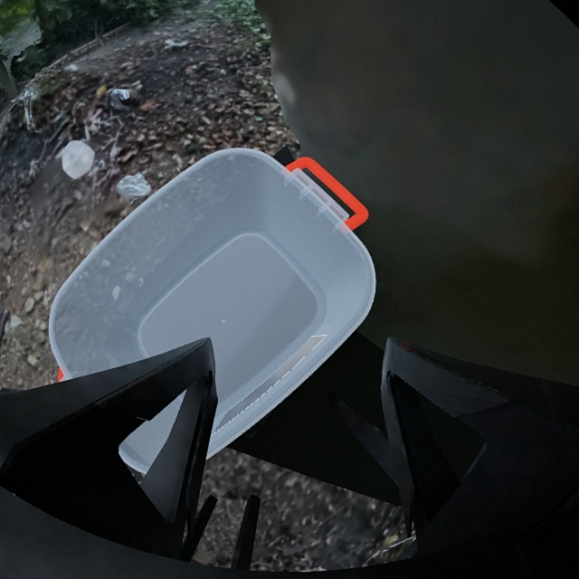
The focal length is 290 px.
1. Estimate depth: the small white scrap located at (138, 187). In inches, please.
51.3 in.
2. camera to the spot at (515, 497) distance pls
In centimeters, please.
2.7 cm.
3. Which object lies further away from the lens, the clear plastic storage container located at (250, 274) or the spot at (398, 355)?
The clear plastic storage container located at (250, 274).
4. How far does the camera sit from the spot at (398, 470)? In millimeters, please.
69 mm.
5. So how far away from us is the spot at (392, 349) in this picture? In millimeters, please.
86 mm.
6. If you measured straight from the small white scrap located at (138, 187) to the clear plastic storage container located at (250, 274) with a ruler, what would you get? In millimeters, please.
1253 mm.
